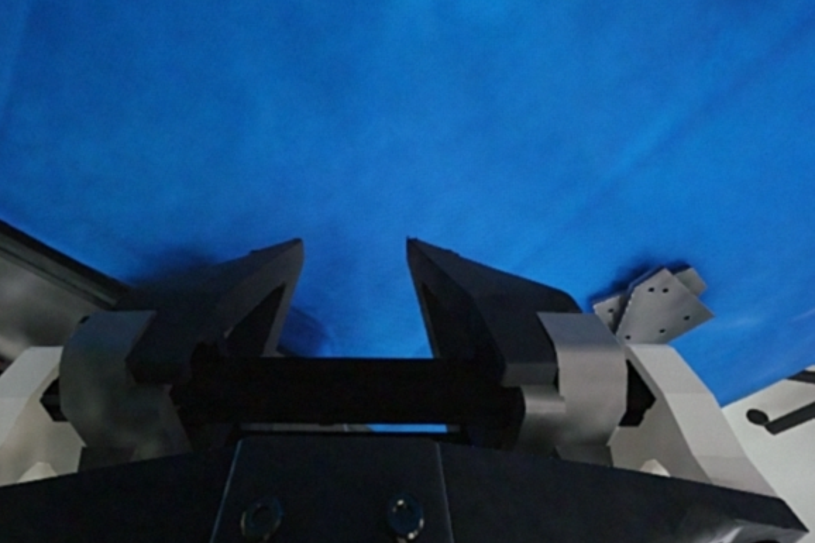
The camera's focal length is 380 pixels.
pixel 687,326 depth:
25.0 centimeters
claw tip to the plate at 656,318 distance:
21.7 centimeters
pixel 687,326 offset left or right of the fingertips:
right 21.5 centimeters
pixel 719,83 lateral side vs the fingertips:
right
TCP approach distance pixel 643,52:
6.7 centimeters
pixel 643,52 lateral offset from jaws:
right 13.8 centimeters
